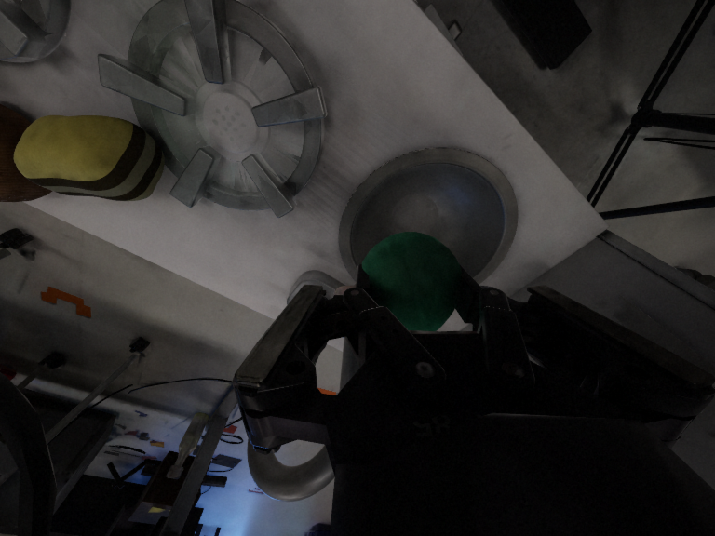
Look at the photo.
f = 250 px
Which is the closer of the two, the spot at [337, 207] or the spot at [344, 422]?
The spot at [344, 422].
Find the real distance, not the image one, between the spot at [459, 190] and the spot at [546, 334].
17.4cm.
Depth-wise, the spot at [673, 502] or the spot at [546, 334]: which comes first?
The spot at [673, 502].
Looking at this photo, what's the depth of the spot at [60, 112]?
18.6cm.
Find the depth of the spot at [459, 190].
25.5cm.
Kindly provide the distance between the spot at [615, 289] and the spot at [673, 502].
24.3cm.
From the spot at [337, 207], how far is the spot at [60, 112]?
21.4cm.
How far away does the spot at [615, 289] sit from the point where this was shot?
20.4cm.
